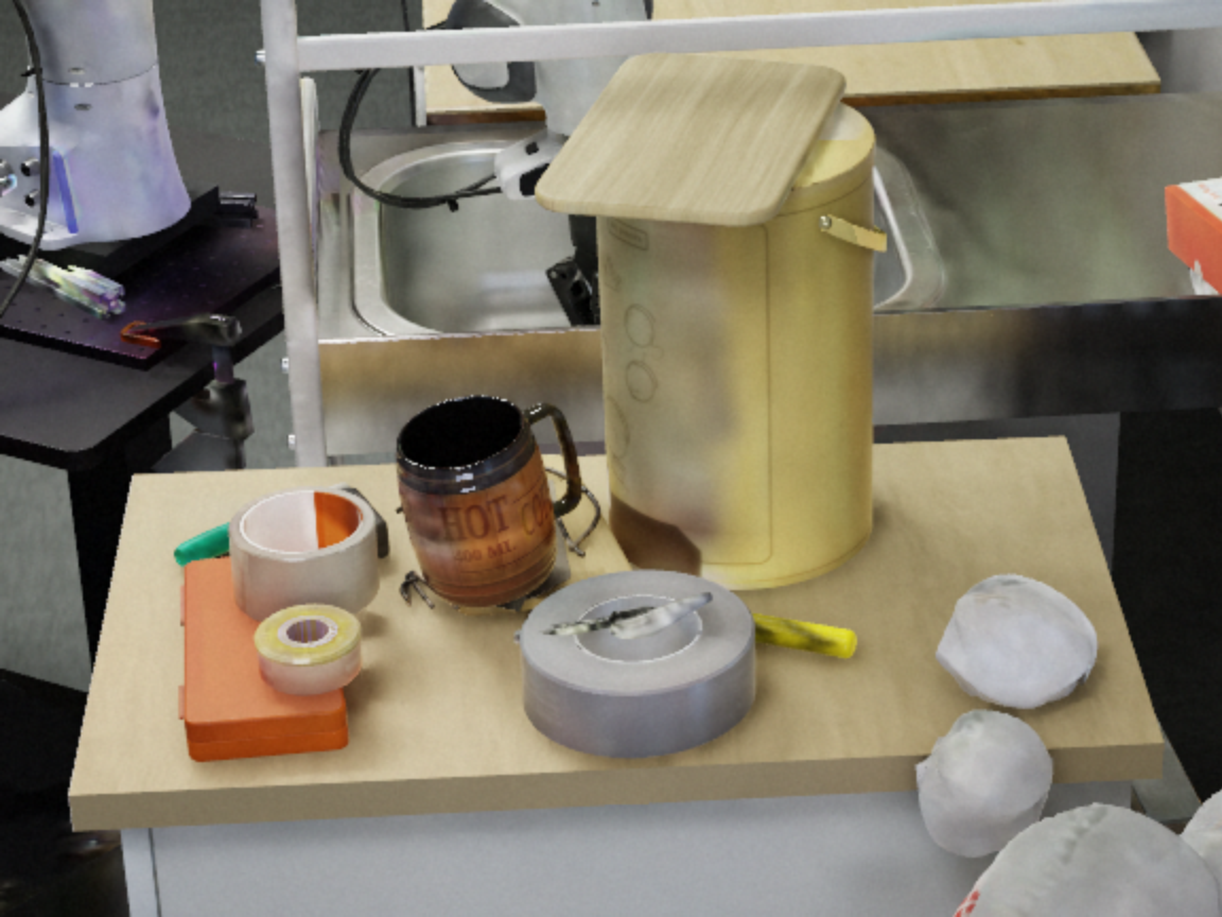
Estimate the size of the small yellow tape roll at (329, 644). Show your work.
Real span ≈ 6.1 cm
Opposite edges: (257, 650), (360, 650)
Apparent span = 360 - 257 = 103 px
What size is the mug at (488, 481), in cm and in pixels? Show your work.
Real span ≈ 13.3 cm
Opposite edges: (468, 397), (518, 598)
Apparent span = √((518 - 468)² + (598 - 397)²) = 207 px
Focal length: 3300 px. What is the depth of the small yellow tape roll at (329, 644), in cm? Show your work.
Depth = focal length × real span / apparent span = 3300 × 6.1 / 103 = 195.4 cm
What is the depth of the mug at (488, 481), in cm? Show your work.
Depth = focal length × real span / apparent span = 3300 × 13.3 / 207 = 212.0 cm
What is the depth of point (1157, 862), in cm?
180.3
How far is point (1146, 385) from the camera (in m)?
2.43
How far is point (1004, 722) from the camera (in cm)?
196.2
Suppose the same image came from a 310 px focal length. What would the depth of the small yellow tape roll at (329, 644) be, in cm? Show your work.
Depth = focal length × real span / apparent span = 310 × 6.1 / 103 = 18.4 cm
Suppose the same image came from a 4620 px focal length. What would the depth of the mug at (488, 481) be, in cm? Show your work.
Depth = focal length × real span / apparent span = 4620 × 13.3 / 207 = 296.8 cm
